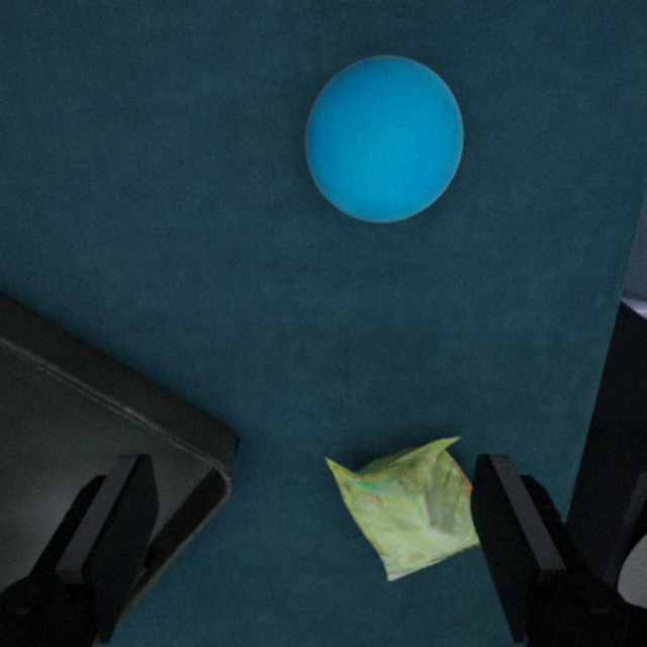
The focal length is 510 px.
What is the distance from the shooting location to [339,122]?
0.188m

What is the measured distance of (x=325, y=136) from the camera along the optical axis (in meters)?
0.193

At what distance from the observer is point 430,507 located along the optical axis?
0.285 meters

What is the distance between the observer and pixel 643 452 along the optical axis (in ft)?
1.133

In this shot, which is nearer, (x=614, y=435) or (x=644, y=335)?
(x=614, y=435)

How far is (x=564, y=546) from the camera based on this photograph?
10.8 centimetres

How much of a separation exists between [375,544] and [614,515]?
17.3 cm

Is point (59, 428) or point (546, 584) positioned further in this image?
point (59, 428)

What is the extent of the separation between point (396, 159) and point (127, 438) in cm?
23.8

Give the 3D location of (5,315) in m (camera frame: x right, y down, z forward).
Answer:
(-0.166, -0.004, 0.265)

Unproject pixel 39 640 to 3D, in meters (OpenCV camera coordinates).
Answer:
(-0.047, 0.052, 0.084)

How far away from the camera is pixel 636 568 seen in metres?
0.331

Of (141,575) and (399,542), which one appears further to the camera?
(141,575)

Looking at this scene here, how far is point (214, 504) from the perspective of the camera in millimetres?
291

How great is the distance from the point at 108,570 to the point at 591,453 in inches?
14.94

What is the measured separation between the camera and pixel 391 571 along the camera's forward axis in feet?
1.115

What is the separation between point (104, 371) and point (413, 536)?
20.1 cm
